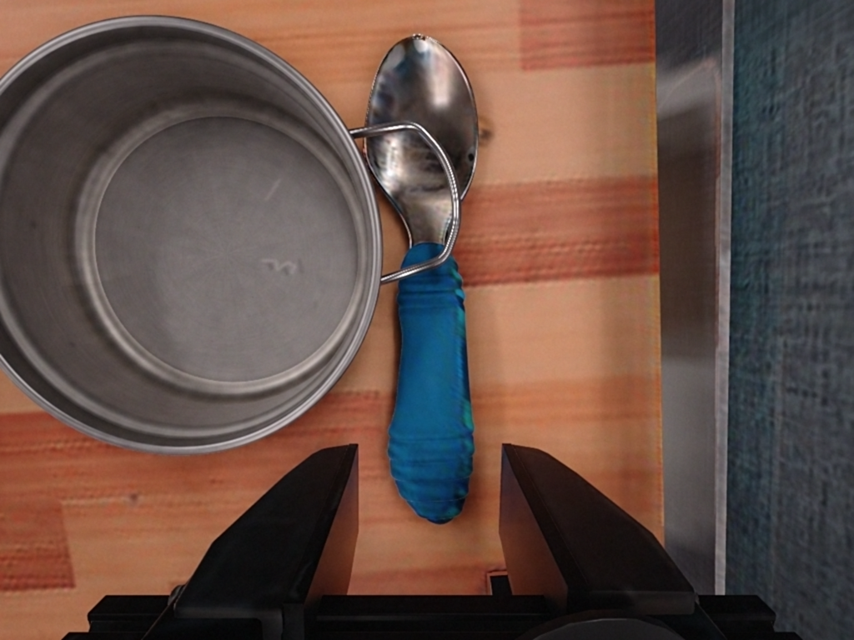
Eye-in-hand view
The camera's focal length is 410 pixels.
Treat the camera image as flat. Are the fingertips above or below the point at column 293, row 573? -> above
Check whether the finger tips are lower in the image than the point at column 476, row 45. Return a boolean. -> true
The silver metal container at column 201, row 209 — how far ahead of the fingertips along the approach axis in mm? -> approx. 28 mm
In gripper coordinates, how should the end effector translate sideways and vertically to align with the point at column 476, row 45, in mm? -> 14 mm to the right / 119 mm up
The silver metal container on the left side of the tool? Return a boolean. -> true
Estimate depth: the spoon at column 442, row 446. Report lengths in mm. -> approx. 118 mm
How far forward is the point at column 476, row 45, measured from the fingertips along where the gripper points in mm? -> approx. 30 mm
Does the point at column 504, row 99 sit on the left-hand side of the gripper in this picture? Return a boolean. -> false
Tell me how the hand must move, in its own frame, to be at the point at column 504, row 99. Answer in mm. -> 22 mm to the right / 105 mm up / 30 mm forward
